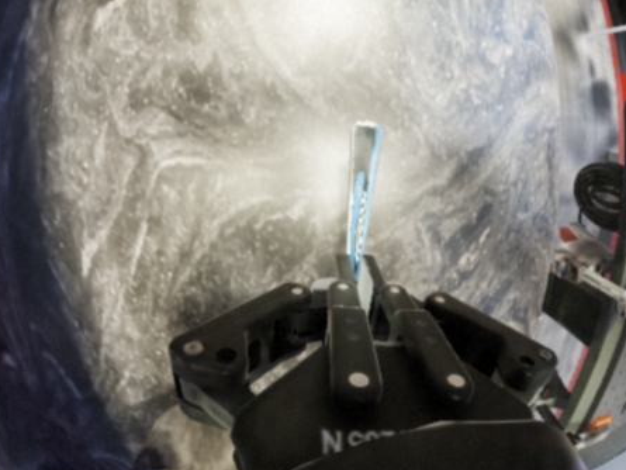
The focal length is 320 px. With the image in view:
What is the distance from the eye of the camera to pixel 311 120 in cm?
18.4

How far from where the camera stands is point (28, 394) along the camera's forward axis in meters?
0.24

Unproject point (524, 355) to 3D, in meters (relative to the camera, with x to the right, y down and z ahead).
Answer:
(0.070, 0.038, 0.086)

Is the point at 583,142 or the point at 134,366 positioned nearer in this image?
the point at 134,366

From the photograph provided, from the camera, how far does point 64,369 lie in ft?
0.75

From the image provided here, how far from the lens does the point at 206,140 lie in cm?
18.5

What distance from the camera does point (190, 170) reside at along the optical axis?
18.9 centimetres

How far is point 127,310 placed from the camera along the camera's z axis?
212 millimetres

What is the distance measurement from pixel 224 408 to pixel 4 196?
0.903 feet

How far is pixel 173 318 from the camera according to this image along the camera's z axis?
21.4 centimetres

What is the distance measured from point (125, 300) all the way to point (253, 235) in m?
0.11

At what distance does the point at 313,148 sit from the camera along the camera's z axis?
18.8 cm

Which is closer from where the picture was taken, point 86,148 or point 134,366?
point 86,148

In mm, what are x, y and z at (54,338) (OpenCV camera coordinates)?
(-237, 91, 219)

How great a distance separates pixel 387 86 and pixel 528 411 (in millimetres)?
178

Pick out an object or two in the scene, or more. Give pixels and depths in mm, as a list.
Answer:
- silver fork (366, 162): 156 mm

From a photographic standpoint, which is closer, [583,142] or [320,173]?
[320,173]

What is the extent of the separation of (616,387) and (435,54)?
436 mm
